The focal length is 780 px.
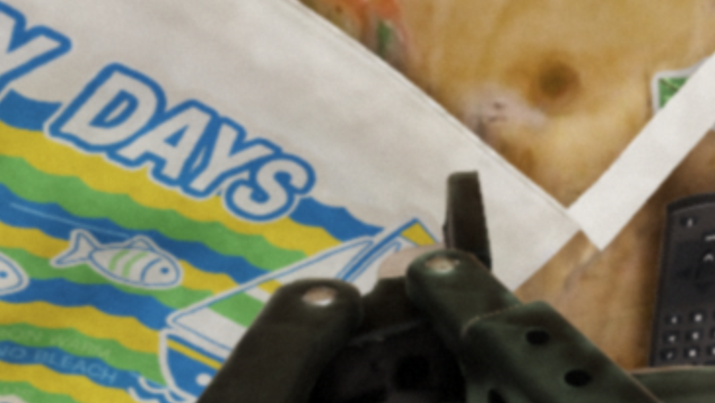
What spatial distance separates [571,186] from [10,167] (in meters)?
0.203

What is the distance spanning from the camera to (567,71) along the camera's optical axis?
28.0 cm

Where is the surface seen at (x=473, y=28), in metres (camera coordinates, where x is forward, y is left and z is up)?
(0.272, -0.041, 0.062)

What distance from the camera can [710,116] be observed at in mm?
280

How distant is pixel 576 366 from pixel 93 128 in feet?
0.756

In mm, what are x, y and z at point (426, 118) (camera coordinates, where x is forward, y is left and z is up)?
(279, -25, 30)

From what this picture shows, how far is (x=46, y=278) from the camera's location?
0.320m

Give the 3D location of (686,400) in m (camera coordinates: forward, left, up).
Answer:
(0.086, -0.038, -0.023)

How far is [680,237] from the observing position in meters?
0.303

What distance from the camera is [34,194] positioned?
0.954 feet

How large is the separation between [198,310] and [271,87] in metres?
0.114

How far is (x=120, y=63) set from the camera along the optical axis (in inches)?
10.43

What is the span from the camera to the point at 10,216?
0.296 m

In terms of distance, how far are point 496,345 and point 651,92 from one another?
22.5 cm

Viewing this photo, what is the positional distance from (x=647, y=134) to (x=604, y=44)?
0.037m

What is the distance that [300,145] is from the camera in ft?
0.955

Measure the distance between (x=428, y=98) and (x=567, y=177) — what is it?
73 mm

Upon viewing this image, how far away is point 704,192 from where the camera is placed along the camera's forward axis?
0.301 metres
